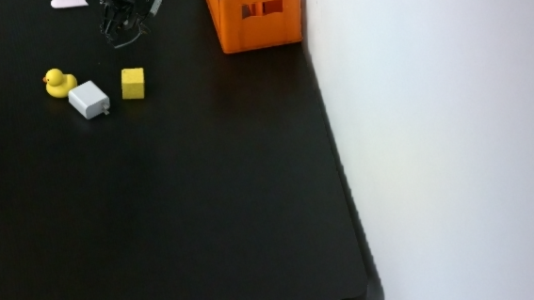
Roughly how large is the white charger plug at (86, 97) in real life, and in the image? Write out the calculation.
Physical size ≈ 5.9 cm
Endpoints: (76, 87), (102, 112)
Apparent size = √((102 - 76)² + (112 - 87)²) = 36 px
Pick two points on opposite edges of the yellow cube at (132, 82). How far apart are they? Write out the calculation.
Physical size ≈ 4.8 cm
Endpoints: (132, 68), (134, 98)
Apparent size = √((134 - 132)² + (98 - 68)²) = 30 px
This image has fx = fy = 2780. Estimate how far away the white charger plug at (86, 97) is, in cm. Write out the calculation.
Distance from the camera = focal length · physical size / apparent size = 2780 · 5.9 / 36 = 455.6 cm
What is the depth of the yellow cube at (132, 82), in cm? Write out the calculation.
Distance from the camera = focal length · physical size / apparent size = 2780 · 4.8 / 30 = 444.8 cm
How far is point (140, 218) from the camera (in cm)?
427.2
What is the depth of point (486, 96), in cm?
326.5
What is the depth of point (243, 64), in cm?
452.3
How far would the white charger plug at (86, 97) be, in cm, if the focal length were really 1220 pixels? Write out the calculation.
Distance from the camera = focal length · physical size / apparent size = 1220 · 5.9 / 36 = 199.9 cm
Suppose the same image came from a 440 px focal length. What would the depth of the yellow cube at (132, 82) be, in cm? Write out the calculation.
Distance from the camera = focal length · physical size / apparent size = 440 · 4.8 / 30 = 70.4 cm
